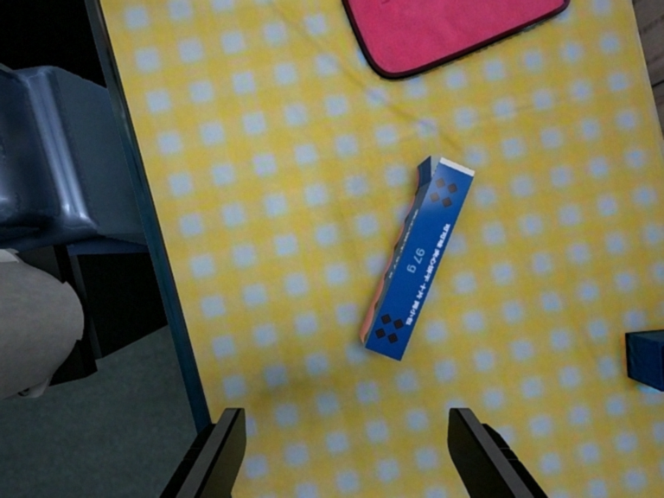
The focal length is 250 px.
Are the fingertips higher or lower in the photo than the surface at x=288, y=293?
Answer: Lower
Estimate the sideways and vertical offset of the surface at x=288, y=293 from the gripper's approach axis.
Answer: 6.5cm to the left and 1.6cm down
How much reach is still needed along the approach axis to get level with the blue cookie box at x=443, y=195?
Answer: 20.6cm
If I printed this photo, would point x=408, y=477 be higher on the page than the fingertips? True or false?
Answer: False
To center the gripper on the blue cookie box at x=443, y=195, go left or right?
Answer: Right
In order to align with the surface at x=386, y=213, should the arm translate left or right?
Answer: Right
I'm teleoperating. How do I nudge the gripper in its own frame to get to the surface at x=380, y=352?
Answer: 5.2cm to the right, 7.3cm down and 18.0cm forward
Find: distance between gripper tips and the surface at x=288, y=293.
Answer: 23.9cm
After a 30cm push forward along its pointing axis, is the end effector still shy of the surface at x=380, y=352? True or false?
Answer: False
